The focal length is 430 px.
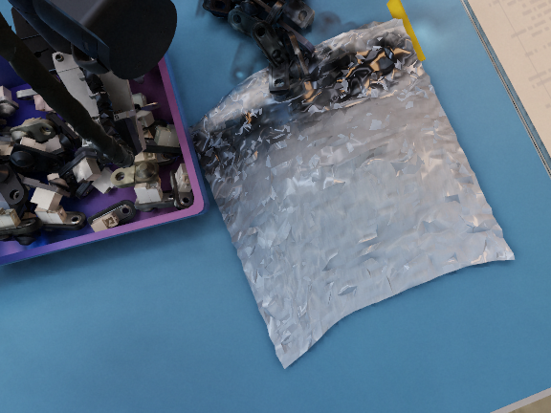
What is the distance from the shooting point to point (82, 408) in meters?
0.45

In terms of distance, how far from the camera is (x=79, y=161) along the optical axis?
0.43 metres

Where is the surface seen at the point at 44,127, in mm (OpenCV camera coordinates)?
(-242, -83, 468)

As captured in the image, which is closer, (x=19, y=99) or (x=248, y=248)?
(x=248, y=248)

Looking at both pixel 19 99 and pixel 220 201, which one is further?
pixel 19 99

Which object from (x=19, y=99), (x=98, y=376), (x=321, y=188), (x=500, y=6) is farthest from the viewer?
(x=19, y=99)

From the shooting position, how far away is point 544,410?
3.589 feet

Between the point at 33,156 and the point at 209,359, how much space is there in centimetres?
26.4

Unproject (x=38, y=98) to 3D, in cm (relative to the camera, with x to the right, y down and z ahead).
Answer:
(-24.6, -11.3, 46.7)

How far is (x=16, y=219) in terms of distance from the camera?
1.440ft

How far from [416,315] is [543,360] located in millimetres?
121

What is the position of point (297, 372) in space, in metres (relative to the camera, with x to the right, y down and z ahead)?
(0.022, 0.162, 0.419)

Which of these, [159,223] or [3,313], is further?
[3,313]

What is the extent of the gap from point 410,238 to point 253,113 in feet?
0.66

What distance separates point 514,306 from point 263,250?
0.24 m

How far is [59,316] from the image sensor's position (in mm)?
462

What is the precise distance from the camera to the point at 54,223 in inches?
17.71

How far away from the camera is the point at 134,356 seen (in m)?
0.45

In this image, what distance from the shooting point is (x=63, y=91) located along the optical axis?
17.9cm

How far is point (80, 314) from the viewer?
0.46m

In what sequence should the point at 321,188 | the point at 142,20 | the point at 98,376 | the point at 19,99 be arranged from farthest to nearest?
1. the point at 19,99
2. the point at 98,376
3. the point at 321,188
4. the point at 142,20

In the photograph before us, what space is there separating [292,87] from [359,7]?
0.363ft

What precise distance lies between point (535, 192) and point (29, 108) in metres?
0.53
